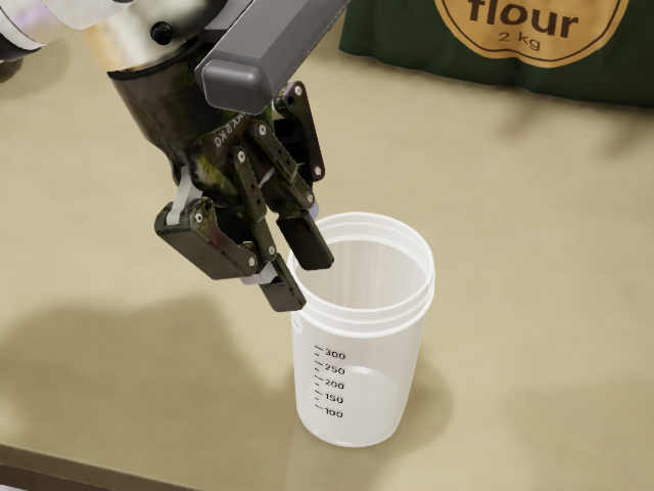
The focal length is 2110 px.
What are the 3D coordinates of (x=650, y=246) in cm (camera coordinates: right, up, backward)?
(23.1, 0.0, -150.3)

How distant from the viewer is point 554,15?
1.55m

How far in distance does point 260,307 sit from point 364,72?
0.897 ft

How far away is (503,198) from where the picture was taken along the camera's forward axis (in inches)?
60.40

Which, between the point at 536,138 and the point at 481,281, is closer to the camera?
the point at 481,281

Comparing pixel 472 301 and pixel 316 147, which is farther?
pixel 472 301

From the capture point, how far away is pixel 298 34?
1.06 metres

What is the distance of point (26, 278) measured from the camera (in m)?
1.45

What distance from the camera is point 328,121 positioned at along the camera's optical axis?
1.59m

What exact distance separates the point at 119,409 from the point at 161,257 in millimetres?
146

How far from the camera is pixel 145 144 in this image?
1.56 metres

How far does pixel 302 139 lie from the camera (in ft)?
3.96

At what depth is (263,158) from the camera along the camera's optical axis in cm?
117.5

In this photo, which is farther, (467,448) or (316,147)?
(467,448)

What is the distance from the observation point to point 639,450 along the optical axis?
1360 millimetres

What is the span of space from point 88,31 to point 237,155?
111 millimetres

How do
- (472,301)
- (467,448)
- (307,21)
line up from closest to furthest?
(307,21)
(467,448)
(472,301)

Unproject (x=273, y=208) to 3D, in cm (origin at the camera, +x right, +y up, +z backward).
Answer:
(-3.1, 2.1, -121.1)

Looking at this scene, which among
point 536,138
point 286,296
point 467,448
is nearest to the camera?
point 286,296

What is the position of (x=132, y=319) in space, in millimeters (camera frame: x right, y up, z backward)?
(-132, -50, -1429)

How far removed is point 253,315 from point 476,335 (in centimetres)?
15.2

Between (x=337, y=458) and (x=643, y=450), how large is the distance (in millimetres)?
198

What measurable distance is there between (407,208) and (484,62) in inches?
6.08
